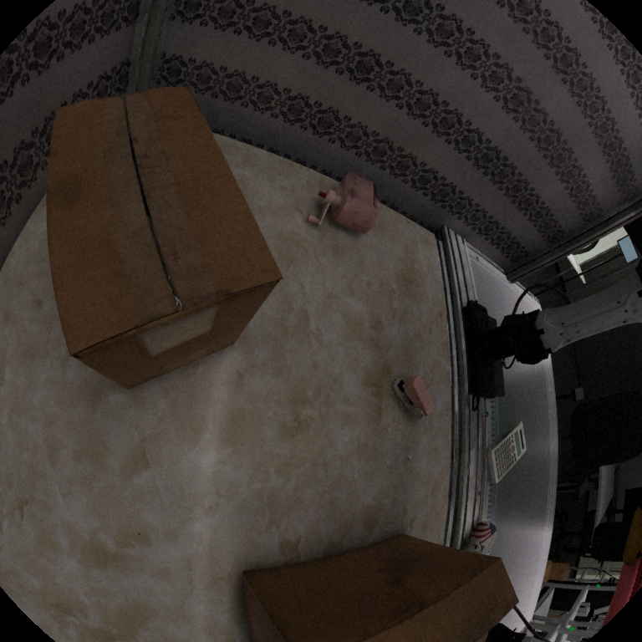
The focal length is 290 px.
From where the picture was taken, the white calculator at pixel <506, 458> is about 0.465 m away.
The picture puts the pink desk accessory at pixel <361, 210> at a depth of 0.411 m.
In the depth comparison of the surface at <429, 466> and the surface at <474, 569>, the closer one is the surface at <474, 569>.
Seen from the camera, the surface at <89, 335> lies at a depth of 0.110 m.
